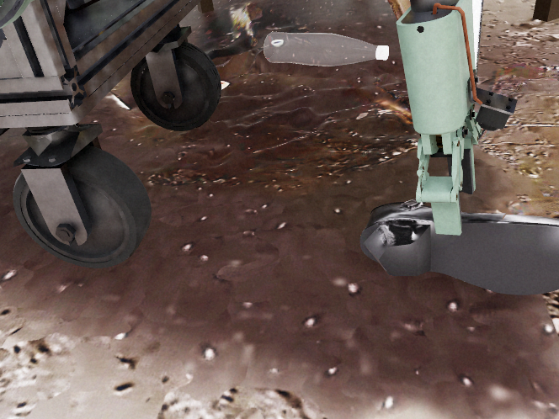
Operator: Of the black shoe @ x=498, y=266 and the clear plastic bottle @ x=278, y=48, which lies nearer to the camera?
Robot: black shoe
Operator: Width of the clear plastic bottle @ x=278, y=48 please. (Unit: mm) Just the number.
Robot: 65
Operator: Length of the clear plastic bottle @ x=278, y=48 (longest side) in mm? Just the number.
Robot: 243
